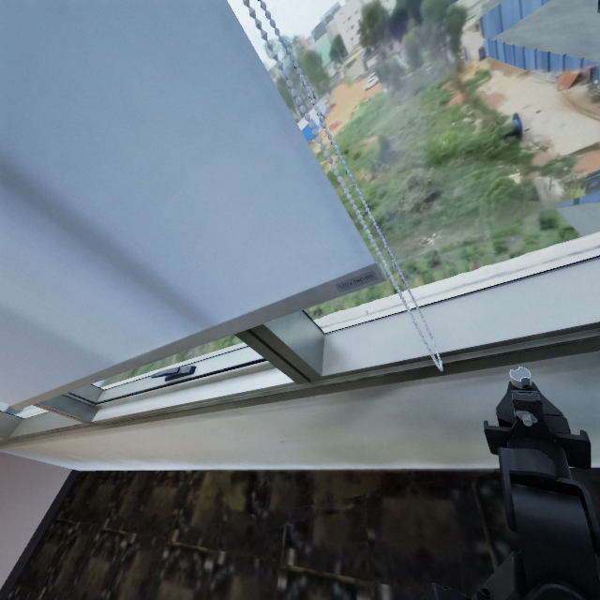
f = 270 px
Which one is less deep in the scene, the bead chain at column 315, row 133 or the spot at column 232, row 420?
bead chain at column 315, row 133

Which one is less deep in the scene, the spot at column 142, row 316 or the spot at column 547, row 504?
spot at column 547, row 504

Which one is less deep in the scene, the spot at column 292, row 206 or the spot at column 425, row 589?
spot at column 292, row 206

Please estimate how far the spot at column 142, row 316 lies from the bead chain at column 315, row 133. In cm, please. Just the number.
43.6

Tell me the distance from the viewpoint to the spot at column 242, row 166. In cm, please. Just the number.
26.9

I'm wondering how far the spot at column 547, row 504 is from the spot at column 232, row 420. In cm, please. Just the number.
103.5

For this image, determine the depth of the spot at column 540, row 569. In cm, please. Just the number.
27.4

